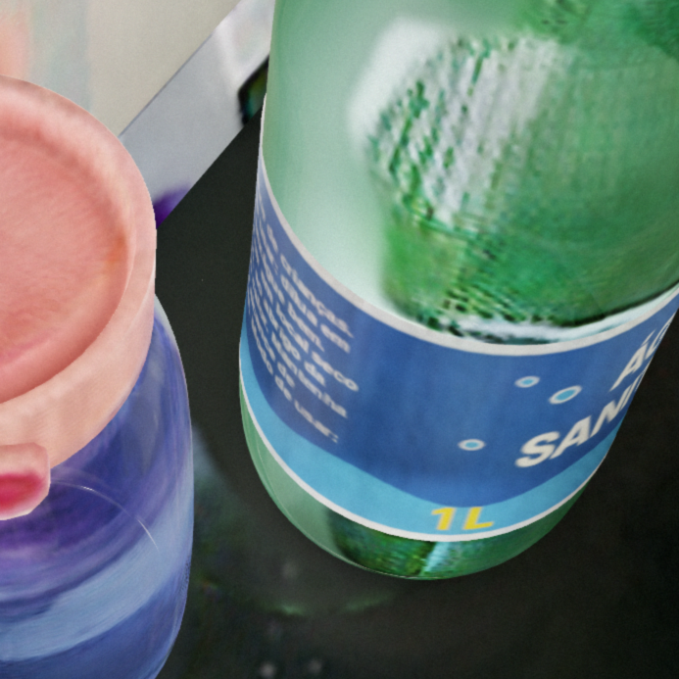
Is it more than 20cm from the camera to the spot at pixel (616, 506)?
yes
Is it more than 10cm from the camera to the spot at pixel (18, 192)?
yes
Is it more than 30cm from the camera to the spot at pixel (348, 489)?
yes
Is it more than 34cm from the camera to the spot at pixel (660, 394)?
yes
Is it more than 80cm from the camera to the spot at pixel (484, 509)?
no
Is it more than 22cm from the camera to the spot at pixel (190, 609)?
yes
